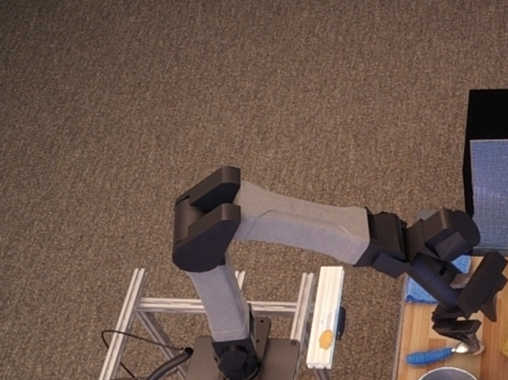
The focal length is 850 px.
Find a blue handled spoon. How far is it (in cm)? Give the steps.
Location: (445, 353)
Opposite edges: (405, 359), (484, 345)
Size in pixels = √((484 − 405)² + (359 − 345)²) = 80 px
Real size ≈ 13.2 cm
Distance = focal length × real size / size in pixels = 850 × 13.2 / 80 = 140.2 cm
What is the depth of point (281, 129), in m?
2.468
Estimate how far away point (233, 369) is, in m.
1.354
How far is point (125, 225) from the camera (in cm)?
234.5
